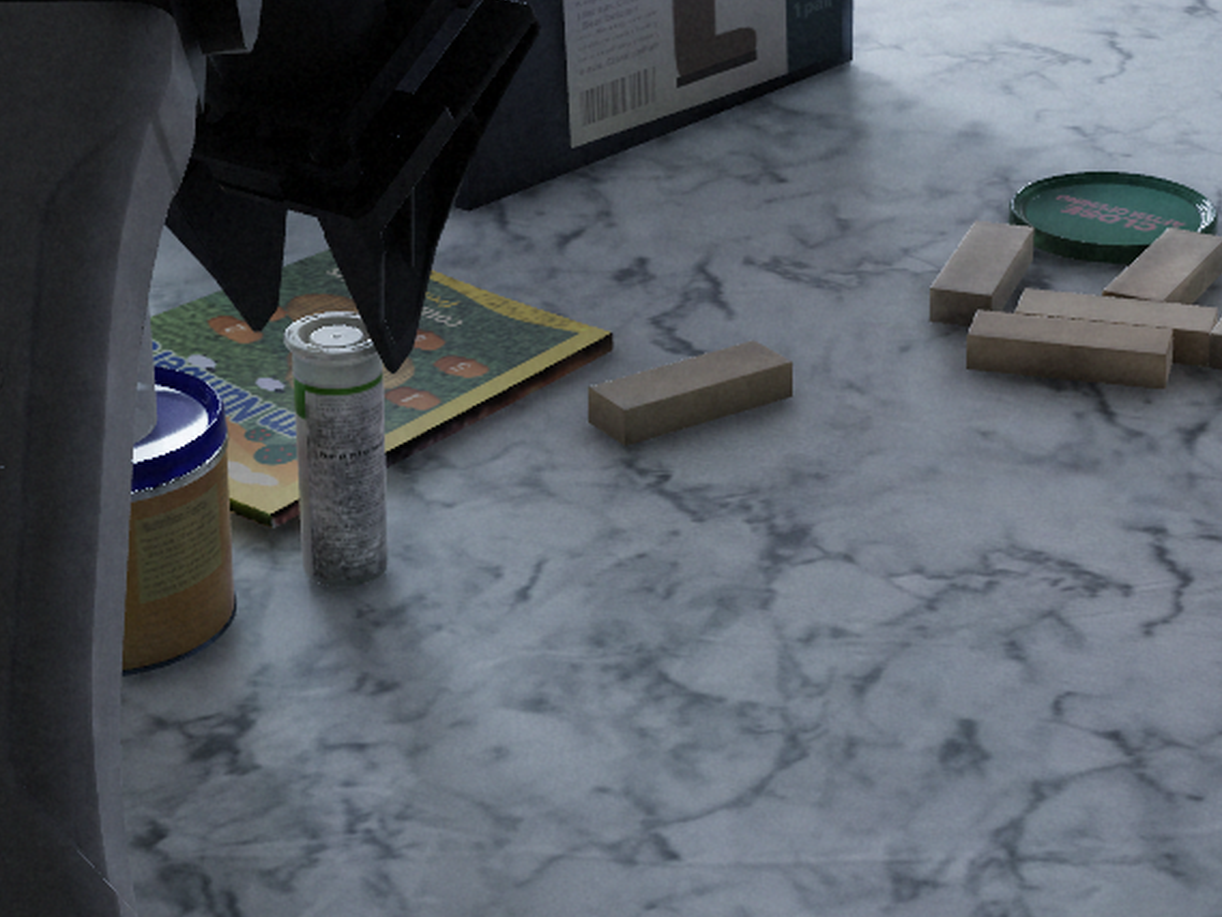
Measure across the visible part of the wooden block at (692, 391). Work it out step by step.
Real span ≈ 8.0 cm
Edges: (588, 421), (792, 363)
Apparent span = √((792 − 588)² + (421 − 363)²) = 212 px
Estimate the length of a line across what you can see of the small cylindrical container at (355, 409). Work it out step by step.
Real span ≈ 2.9 cm
Edges: (298, 470), (386, 468)
Apparent span = √((386 − 298)² + (470 − 468)²) = 88 px
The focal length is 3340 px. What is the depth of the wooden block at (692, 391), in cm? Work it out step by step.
Depth = focal length × real span ÷ apparent span = 3340 × 8.0 ÷ 212 = 126.0 cm
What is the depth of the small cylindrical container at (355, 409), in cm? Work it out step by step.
Depth = focal length × real span ÷ apparent span = 3340 × 2.9 ÷ 88 = 110.1 cm
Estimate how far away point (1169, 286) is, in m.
1.301
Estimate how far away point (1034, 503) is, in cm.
115.9
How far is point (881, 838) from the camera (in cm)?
95.9
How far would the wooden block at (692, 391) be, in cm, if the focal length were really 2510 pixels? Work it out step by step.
Depth = focal length × real span ÷ apparent span = 2510 × 8.0 ÷ 212 = 94.7 cm
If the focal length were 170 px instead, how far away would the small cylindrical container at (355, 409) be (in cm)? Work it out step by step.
Depth = focal length × real span ÷ apparent span = 170 × 2.9 ÷ 88 = 5.6 cm
